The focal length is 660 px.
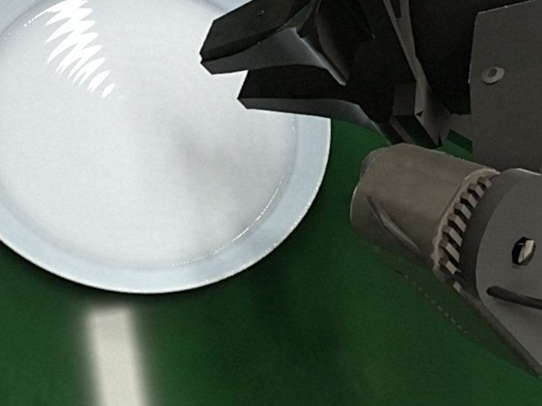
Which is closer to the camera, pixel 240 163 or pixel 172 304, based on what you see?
pixel 172 304

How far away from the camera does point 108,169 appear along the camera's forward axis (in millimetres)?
312

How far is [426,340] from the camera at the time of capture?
33.4 cm

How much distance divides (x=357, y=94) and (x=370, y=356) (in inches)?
5.91

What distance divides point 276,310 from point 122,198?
3.51 inches

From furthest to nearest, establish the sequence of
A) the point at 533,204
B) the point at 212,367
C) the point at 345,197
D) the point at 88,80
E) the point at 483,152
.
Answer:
1. the point at 345,197
2. the point at 88,80
3. the point at 212,367
4. the point at 483,152
5. the point at 533,204

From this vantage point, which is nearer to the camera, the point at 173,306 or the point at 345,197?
the point at 173,306

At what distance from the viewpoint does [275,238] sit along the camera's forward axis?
12.11 inches

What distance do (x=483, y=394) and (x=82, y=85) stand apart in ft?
0.82

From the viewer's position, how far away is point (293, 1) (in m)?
0.21

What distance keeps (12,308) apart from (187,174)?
0.10 metres

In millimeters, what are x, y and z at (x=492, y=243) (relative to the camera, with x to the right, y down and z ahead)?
(42, 8, 125)

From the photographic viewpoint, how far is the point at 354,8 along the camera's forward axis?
0.642 feet

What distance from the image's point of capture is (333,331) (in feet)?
1.05

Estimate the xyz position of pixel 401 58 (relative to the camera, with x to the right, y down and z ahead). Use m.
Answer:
(0.035, -0.039, 0.177)

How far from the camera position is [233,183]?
32.7 centimetres

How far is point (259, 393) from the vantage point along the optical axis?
30.3cm
